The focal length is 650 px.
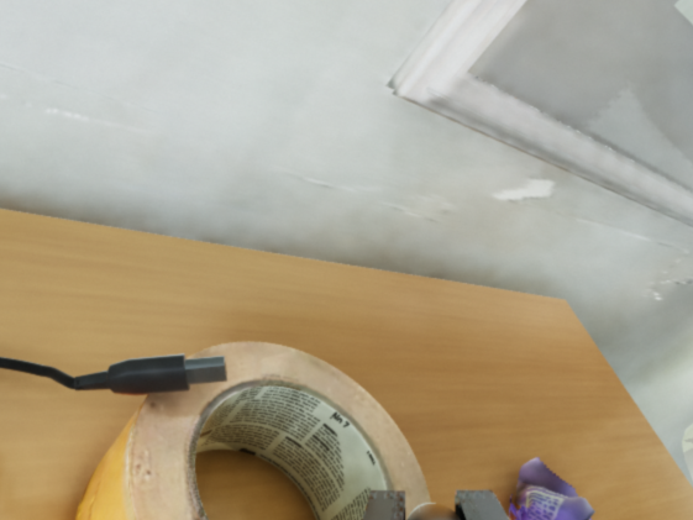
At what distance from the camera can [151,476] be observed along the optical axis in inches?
7.88

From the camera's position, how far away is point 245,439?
0.276 metres

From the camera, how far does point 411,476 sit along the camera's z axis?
257 millimetres

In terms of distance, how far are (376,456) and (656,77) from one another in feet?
1.079

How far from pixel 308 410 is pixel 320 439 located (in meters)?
0.015

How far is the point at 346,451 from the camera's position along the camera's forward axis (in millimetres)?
265

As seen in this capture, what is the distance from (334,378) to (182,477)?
0.271 ft

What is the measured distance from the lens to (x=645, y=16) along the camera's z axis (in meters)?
0.374

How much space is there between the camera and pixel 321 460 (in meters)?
0.273

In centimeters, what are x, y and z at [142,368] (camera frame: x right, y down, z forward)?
(-6.3, 3.4, 21.0)

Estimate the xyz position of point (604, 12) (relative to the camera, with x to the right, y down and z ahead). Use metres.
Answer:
(0.151, -0.144, 0.362)

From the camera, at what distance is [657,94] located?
43.6 centimetres

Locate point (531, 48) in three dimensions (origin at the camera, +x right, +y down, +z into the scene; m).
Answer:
(0.109, -0.123, 0.367)

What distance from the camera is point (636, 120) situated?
1.481 feet

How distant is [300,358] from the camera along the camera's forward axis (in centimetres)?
27.0

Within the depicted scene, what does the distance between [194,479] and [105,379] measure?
4.2 centimetres
